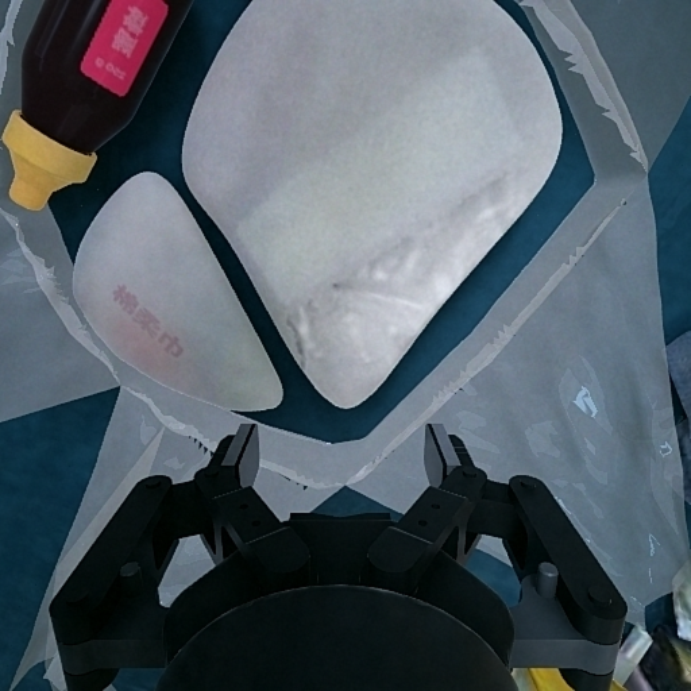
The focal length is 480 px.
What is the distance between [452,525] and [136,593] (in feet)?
0.285

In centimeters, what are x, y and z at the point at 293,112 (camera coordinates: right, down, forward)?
(-2.7, -12.2, 25.0)

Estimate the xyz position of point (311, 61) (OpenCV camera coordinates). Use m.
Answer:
(-0.018, -0.146, 0.244)

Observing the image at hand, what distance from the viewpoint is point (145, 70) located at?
251mm

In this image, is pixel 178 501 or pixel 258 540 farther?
pixel 178 501

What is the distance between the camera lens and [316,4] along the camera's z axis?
24.2 cm

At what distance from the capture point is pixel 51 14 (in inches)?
8.90

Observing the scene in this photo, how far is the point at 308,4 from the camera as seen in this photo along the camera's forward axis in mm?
243

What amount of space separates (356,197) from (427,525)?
0.605ft

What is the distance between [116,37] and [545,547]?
0.283m

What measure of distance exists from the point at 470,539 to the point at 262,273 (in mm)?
189

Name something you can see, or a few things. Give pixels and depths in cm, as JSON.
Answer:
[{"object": "white pack", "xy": [389, 96], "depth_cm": 24.6}]

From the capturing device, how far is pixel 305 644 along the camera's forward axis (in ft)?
0.244

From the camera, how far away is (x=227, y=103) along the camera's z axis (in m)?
0.264

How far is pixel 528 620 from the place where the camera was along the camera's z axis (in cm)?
11.7

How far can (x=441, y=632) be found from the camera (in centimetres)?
8.1

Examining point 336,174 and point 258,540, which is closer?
point 258,540

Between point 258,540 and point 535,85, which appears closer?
point 258,540
